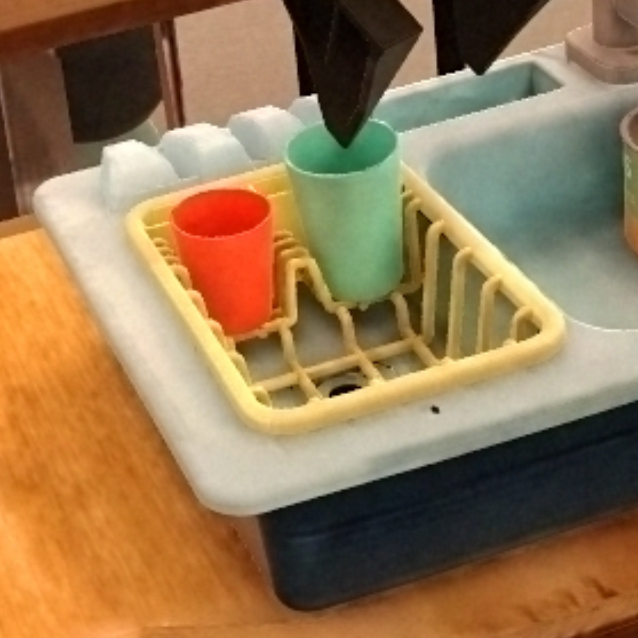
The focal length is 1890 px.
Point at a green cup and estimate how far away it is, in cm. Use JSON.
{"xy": [360, 225], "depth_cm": 79.9}
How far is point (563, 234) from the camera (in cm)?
88.7
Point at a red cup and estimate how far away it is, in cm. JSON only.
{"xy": [234, 257], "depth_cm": 78.9}
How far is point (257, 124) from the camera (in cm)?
87.3
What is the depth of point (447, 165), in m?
0.873
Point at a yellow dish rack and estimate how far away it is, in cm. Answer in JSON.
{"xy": [142, 236], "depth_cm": 81.9}
